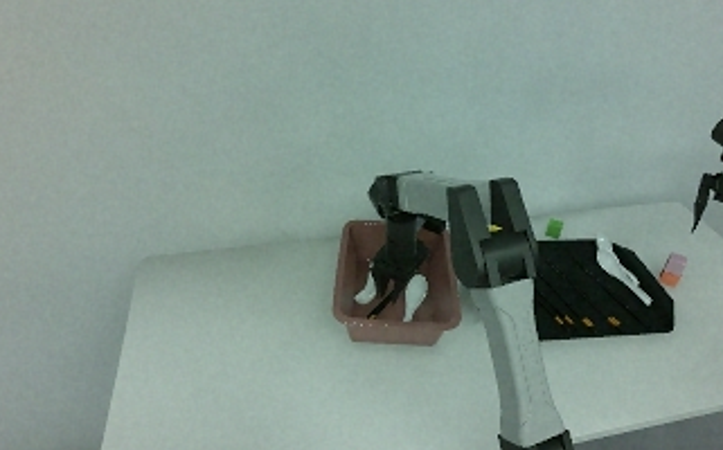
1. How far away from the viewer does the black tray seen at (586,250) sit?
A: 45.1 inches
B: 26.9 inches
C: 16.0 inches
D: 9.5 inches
A: 45.1 inches
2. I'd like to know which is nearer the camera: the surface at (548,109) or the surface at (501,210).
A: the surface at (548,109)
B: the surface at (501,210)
B: the surface at (501,210)
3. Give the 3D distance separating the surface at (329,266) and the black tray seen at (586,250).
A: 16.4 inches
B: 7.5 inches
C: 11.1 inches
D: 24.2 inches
D: 24.2 inches
